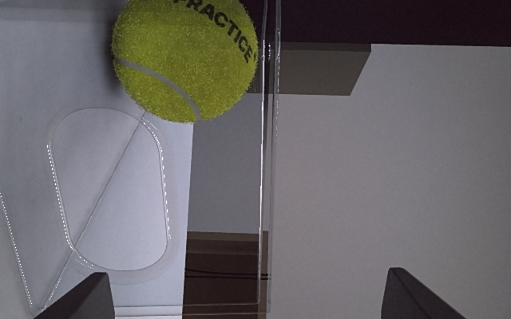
Distance from the fingertips to the surface at <79, 233>: 0.113 m.
Distance from the fingertips to the surface at <116, 121>: 0.158 m.
Distance from the fingertips to the surface at <118, 124>: 0.160 m.
